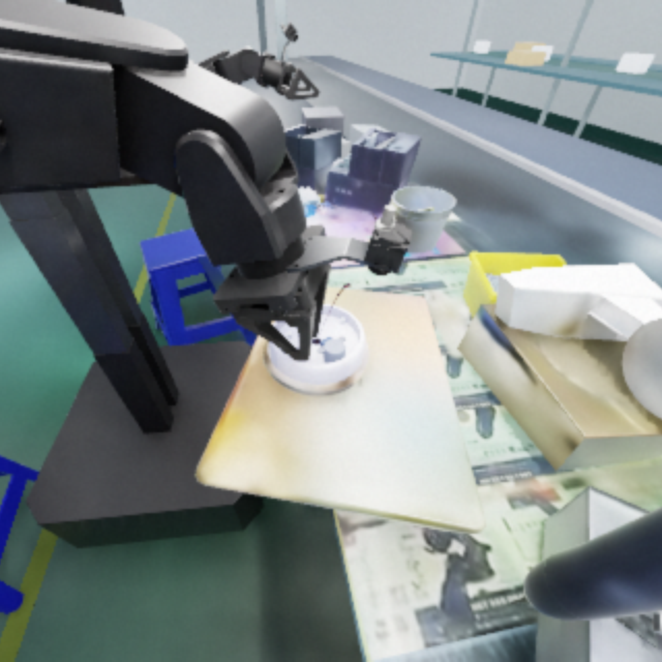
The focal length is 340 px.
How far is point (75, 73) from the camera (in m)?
0.158
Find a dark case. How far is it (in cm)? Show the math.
Location: (369, 164)
Opposite edges: (359, 210), (382, 130)
Apparent size = √((382 − 359)² + (210 − 130)²) = 83 px
True size ≈ 20.7 cm
Distance from the camera = focal length × true size / apparent size = 340 × 20.7 / 83 = 84.8 cm
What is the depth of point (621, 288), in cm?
35.6
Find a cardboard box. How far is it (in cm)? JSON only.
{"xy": [534, 381], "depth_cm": 36.1}
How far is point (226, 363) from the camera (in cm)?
122.0
